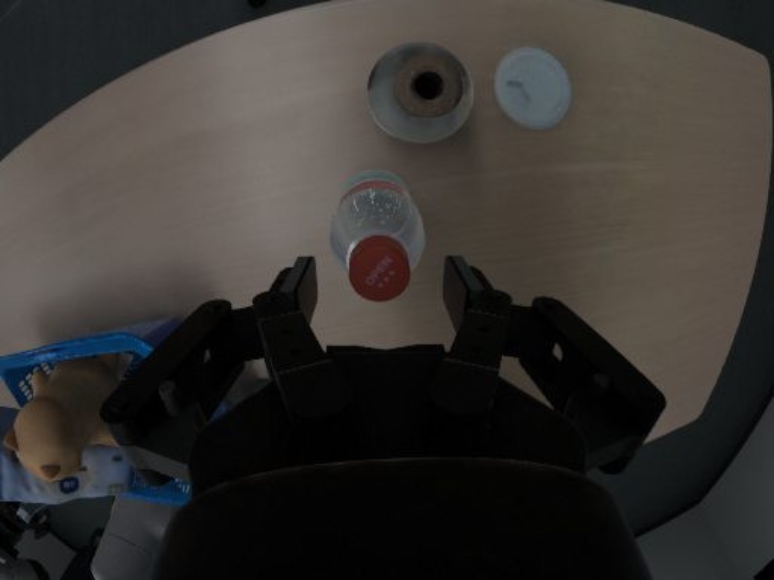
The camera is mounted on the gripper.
1. how far do the fingers have to go forward to get to the white round disc
Use centimetres. Number only.
16.8
2. how much do i slide the jaws over and up or down so they're lined up on the clear bottle near (362, 203)
Use centimetres. Number only. Positive means right and down.
[-0.9, -2.4]
3. What is the projected distance from the fingertips to the clear bottle near (362, 203) along the approach direction (centimetres)? Number only.
4.6
4. Quick one: is the white round disc leftward of the tool tip?
no
5. What's the distance between the gripper's fingertips and the spot at (180, 101) (centimetres)? Number only.
26.8
6. If I'm the end effector, what's the offset to the spot at (135, 82) from my fingertips (centimetres)? Number only. Use signs: + is right and down and forward.
[-23.3, -13.8, +16.8]
7. The spot at (531, 44): left or right of the hand?
right
